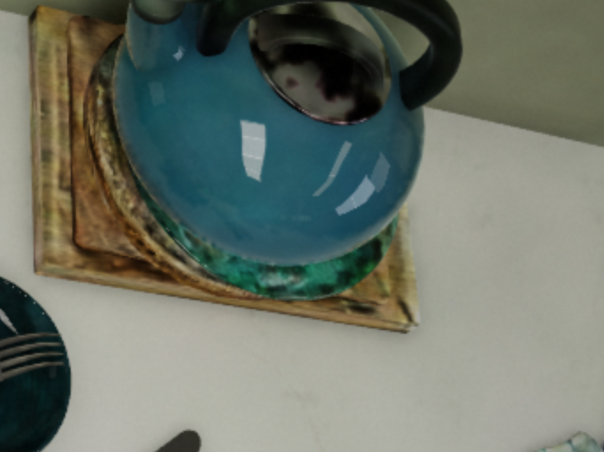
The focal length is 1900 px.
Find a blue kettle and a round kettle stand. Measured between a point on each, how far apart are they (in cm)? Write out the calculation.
Blue kettle: at (232, 131), depth ≈ 111.2 cm
Round kettle stand: at (142, 233), depth ≈ 118.9 cm
Gap in the image plane ≈ 7.8 cm
Depth gap = 118.9 - 111.2 = 7.7 cm
Distance = sqrt(gap in the image plane^2 + depth gap^2) = sqrt(7.8^2 + 7.7^2) = 11.0 cm
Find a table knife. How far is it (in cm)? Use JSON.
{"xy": [184, 447], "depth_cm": 118.5}
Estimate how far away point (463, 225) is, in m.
1.375
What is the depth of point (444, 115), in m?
1.408
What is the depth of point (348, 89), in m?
1.137
